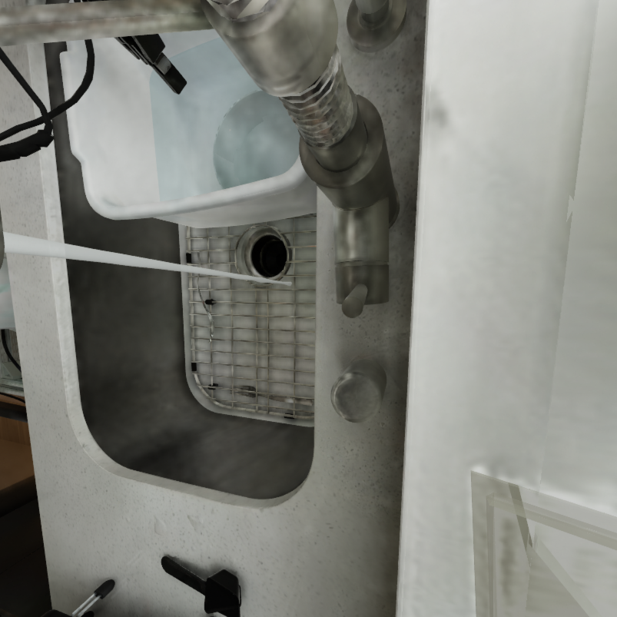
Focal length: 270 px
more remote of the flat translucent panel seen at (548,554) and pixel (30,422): pixel (30,422)
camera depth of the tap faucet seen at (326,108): 11.2 centimeters
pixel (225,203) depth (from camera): 37.2 centimeters
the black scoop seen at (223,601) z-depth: 32.2 centimeters
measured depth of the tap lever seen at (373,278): 19.0 centimeters
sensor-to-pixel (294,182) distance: 33.2 centimeters
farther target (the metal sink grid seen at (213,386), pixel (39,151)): the metal sink grid seen at (213,386)
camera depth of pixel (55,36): 8.9 centimeters
